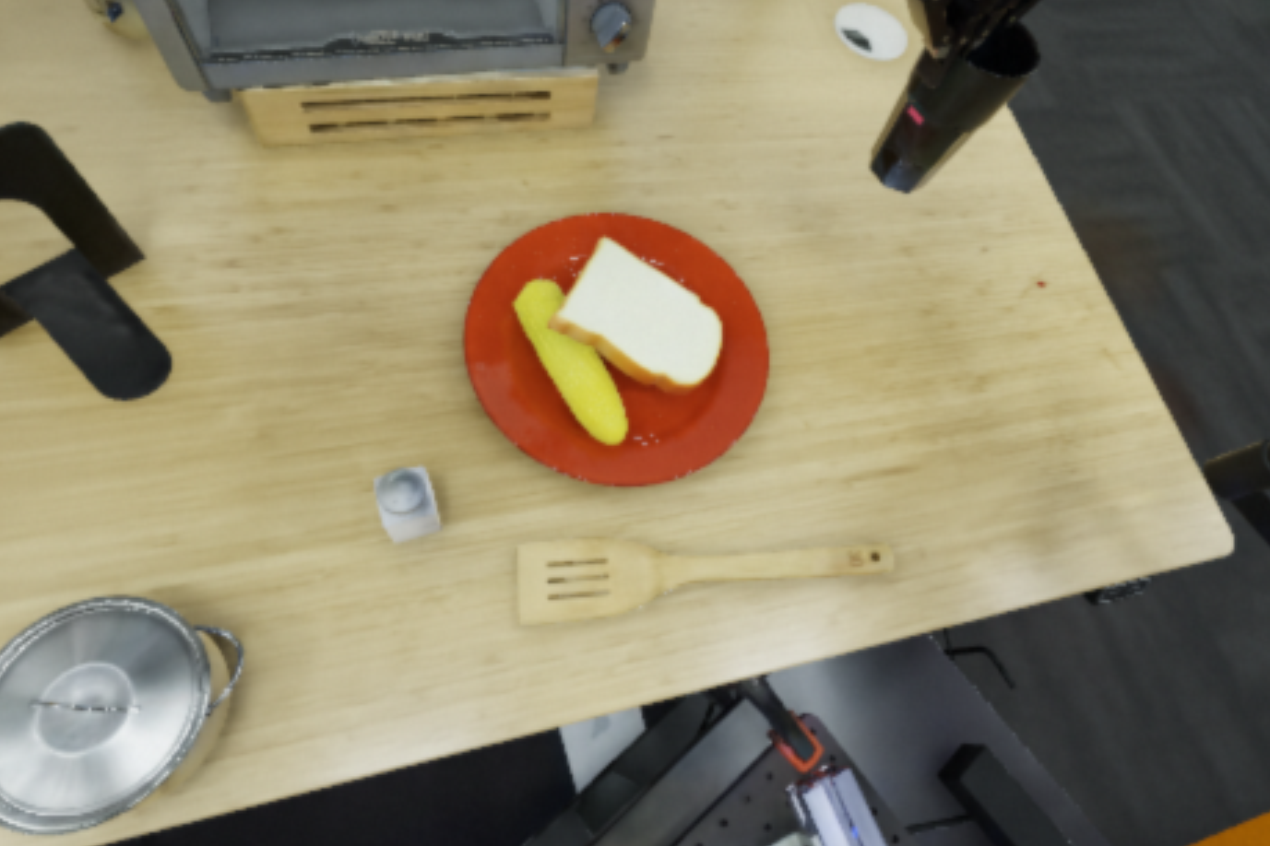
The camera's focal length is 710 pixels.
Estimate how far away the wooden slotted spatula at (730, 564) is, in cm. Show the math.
True size: about 29.8 cm
Opposite edges: (517, 585), (890, 549)
Size in the image = sqrt((890 - 517)^2 + (585 - 549)^2) = 375 px
Distance = focal length * true size / size in the image = 710 * 29.8 / 375 = 56.4 cm
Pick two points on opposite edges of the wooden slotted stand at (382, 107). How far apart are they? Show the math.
True size: about 29.8 cm
Opposite edges: (249, 116), (594, 95)
Size in the image = sqrt((594 - 249)^2 + (116 - 95)^2) = 346 px
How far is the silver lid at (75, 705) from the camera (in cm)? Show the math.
True size: about 12.1 cm
Opposite edges: (11, 641), (157, 787)
Size in the image = sqrt((157 - 11)^2 + (787 - 641)^2) = 206 px
Distance = focal length * true size / size in the image = 710 * 12.1 / 206 = 41.7 cm
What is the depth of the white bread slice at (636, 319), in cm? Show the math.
True size: about 13.3 cm
Opposite edges: (575, 281), (713, 367)
Size in the image = sqrt((713 - 575)^2 + (367 - 281)^2) = 163 px
Distance = focal length * true size / size in the image = 710 * 13.3 / 163 = 57.9 cm
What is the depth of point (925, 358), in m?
0.675
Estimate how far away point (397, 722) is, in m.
0.472
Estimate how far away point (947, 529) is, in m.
0.606
